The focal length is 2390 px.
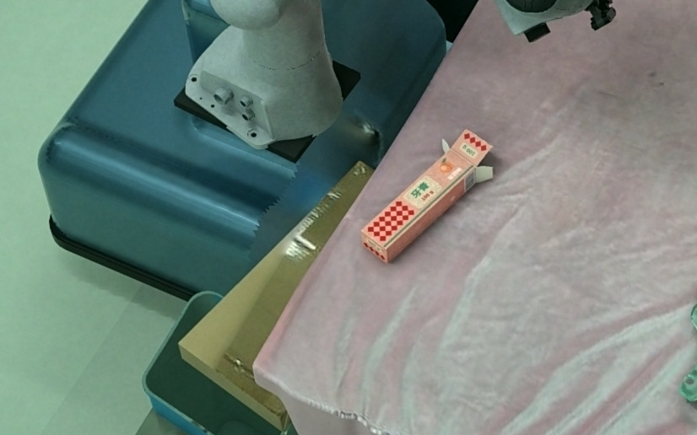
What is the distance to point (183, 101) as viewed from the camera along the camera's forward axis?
3345 millimetres

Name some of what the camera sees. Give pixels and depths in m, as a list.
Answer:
- toothpaste carton [444, 190]: 3.201 m

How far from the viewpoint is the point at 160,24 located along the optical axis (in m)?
3.90

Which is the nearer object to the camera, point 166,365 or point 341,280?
point 341,280

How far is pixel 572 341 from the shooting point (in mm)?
3097

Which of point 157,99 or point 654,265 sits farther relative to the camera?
point 157,99

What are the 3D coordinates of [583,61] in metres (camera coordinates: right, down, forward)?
(0.330, -0.219, 3.357)

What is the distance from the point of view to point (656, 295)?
312.9 cm

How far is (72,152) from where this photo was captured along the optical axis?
3.75m

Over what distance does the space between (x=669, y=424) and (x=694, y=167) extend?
1.327 feet

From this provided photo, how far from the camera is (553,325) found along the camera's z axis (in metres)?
3.11

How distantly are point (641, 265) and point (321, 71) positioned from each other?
506 millimetres

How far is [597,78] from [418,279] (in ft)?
1.35

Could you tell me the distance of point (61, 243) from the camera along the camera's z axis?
3926mm

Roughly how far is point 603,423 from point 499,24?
66.6 cm

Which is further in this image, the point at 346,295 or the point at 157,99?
the point at 157,99

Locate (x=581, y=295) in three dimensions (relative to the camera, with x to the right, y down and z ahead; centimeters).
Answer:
(30.6, 10.2, 313.6)

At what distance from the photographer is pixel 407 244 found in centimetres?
319.3
